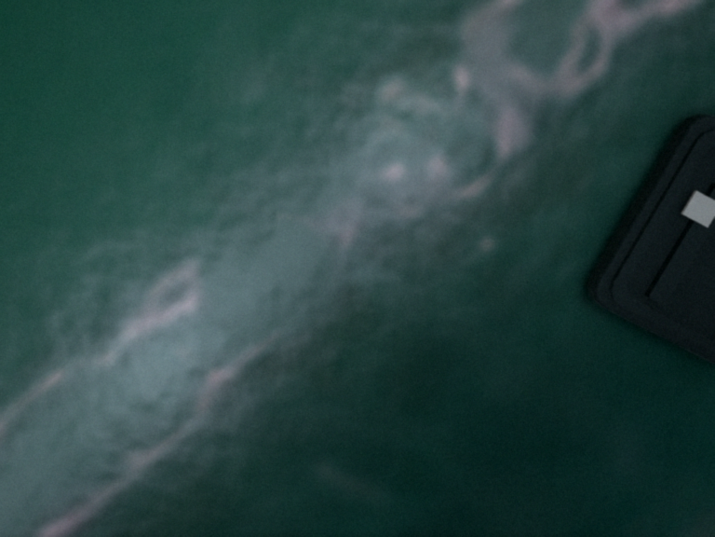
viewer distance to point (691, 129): 13 cm.
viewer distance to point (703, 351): 14 cm.
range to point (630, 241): 14 cm.
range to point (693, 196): 13 cm.
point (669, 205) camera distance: 13 cm.
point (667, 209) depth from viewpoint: 13 cm.
